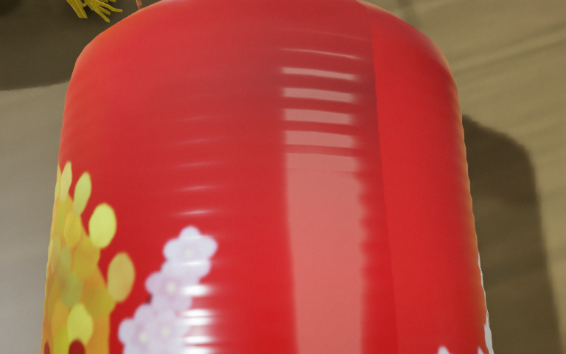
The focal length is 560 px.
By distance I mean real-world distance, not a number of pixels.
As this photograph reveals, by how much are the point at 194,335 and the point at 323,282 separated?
0.91 inches

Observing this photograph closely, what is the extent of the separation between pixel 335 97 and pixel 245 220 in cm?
3.0

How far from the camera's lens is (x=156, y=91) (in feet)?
0.357

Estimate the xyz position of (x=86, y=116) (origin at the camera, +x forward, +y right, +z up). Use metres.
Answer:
(0.119, -0.042, 0.013)

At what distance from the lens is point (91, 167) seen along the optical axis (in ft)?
0.374

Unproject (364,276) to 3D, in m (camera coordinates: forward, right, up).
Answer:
(0.098, 0.014, -0.017)

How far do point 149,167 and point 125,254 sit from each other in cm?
1.7

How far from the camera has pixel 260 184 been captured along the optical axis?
100 mm

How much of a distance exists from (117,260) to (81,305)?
12mm

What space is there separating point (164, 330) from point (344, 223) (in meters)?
0.036

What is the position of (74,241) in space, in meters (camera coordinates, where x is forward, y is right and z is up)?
(0.113, -0.042, -0.013)

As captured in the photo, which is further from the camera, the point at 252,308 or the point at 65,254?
the point at 65,254

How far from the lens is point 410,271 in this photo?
0.337ft

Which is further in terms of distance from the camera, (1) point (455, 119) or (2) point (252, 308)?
(1) point (455, 119)

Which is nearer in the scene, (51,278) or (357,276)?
(357,276)

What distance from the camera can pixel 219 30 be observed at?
0.358ft

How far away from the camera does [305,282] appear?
9.5 cm

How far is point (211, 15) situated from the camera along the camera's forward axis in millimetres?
111

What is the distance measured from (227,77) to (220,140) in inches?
0.49

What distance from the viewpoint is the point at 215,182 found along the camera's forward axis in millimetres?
100

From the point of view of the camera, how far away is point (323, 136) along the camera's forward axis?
0.104 m
